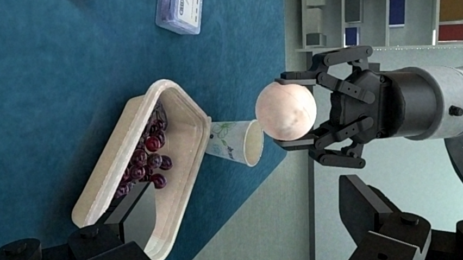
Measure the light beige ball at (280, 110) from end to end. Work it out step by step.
Actual span ≈ 6.0 cm
Endpoints: (255, 108), (315, 115)
Span in pixels = √((315 - 255)² + (115 - 108)²) = 60 px
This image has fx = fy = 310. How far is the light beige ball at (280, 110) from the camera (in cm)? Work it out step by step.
Depth = focal length × actual span / span in pixels = 310 × 6.0 / 60 = 31.0 cm
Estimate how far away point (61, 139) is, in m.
0.288
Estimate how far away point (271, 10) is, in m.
0.757
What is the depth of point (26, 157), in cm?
26.1
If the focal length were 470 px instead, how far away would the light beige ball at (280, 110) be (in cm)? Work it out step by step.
Depth = focal length × actual span / span in pixels = 470 × 6.0 / 60 = 47.0 cm
